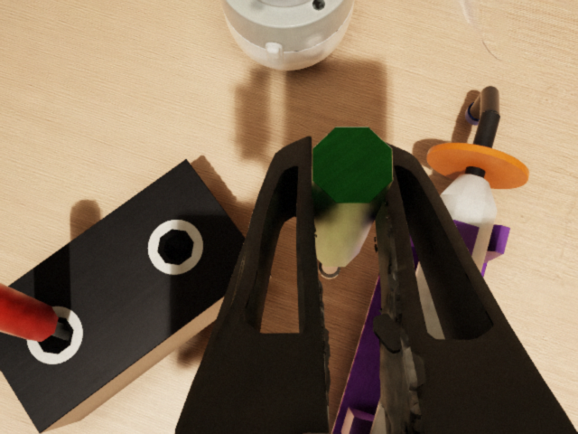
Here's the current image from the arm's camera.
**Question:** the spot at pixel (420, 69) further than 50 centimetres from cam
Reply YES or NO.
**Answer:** NO

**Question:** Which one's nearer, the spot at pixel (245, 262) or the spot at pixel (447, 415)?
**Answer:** The spot at pixel (447, 415)

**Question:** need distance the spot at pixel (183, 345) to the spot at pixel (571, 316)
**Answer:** 15.8 centimetres

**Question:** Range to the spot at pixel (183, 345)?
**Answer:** 25.0 centimetres

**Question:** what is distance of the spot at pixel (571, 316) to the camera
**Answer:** 24.6 centimetres

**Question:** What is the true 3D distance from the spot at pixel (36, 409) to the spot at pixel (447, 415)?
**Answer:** 18.2 centimetres

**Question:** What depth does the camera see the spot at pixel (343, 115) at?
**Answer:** 26.8 centimetres

